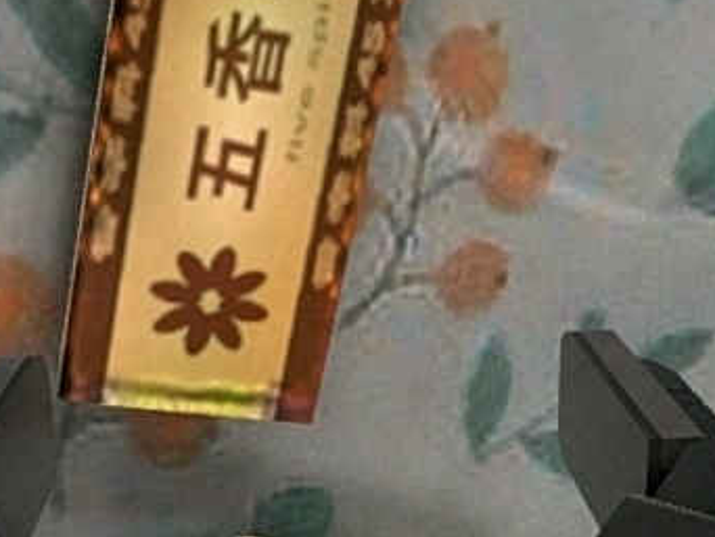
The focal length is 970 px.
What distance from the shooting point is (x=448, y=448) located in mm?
259

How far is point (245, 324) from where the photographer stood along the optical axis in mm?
206

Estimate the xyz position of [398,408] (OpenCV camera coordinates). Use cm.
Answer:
(1.0, 3.6, 25.2)

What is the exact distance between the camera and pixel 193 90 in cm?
18.8

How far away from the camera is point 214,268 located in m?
0.200

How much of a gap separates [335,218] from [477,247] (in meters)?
0.053

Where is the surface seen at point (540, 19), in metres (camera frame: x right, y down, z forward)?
(0.043, -0.059, 0.230)

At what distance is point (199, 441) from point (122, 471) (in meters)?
0.020

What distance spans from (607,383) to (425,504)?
0.465ft

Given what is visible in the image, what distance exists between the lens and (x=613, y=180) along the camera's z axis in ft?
0.814

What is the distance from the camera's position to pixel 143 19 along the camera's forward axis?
0.182 metres

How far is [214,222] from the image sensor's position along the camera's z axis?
0.198 meters

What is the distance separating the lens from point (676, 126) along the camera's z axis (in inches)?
9.77

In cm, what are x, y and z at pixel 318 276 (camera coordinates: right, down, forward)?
(-0.8, 0.2, 20.7)

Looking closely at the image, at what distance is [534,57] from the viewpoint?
0.764 feet

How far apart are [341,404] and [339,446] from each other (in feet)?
0.038
